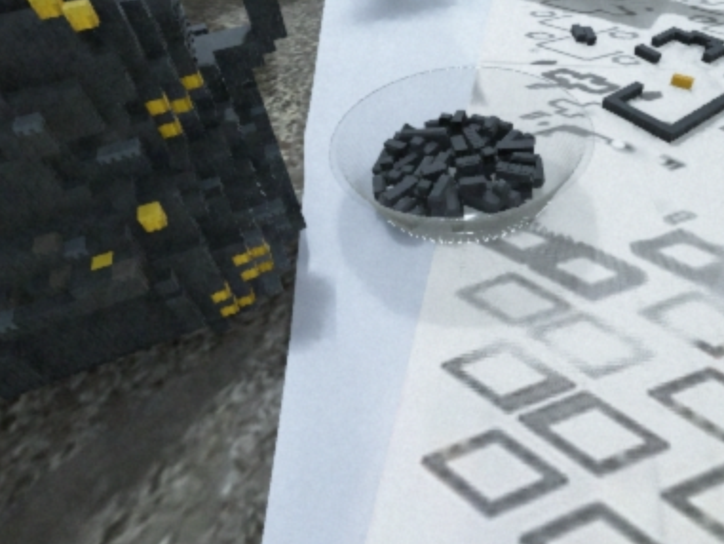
**Given the clear plastic bowl seen at (379, 122) and pixel (118, 257), return the one closer to the camera.**
Pixel (118, 257)

**Who's farther from the camera here, pixel (624, 533) or pixel (215, 50)?**
Pixel (215, 50)

**What's the depth of pixel (453, 303) in this frame?**
About 24.9 cm

**Is pixel (365, 82) nearer the camera than pixel (398, 6), or is it the reverse?**
Pixel (365, 82)

**From where this photo was taken, how far away is pixel (694, 484)?**
About 17.8 cm

**Any idea how far the clear plastic bowl seen at (379, 122) is from pixel (398, 6)?**
About 25.0 cm

**Checking: how far is pixel (365, 82) from pixel (118, 257)?**
About 26.0 cm

**How far is pixel (215, 50) away from pixel (624, 533)?**
About 26.4 cm

